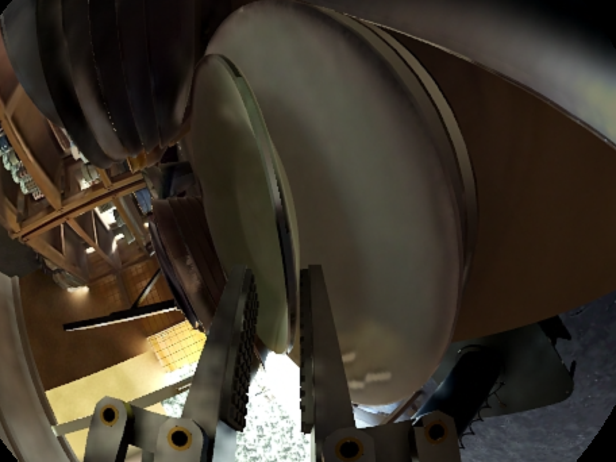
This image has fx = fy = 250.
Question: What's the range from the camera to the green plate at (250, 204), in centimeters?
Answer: The green plate at (250, 204) sits about 12.5 centimeters away.

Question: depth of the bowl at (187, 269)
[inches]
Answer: Maybe 8.7 inches.

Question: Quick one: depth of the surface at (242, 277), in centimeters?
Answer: About 8.3 centimeters.

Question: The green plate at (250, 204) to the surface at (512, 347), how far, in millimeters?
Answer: It comes to 778 millimeters.

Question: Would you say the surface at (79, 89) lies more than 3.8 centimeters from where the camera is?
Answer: Yep.

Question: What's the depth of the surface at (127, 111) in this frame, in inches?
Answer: Looks like 3.9 inches.

